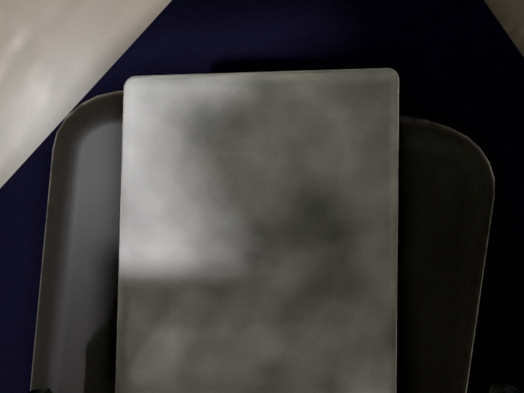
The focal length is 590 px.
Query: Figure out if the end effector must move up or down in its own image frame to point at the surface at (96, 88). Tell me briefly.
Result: Up, in the image.
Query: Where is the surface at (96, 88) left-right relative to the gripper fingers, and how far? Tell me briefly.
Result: Looks like 38 mm left.
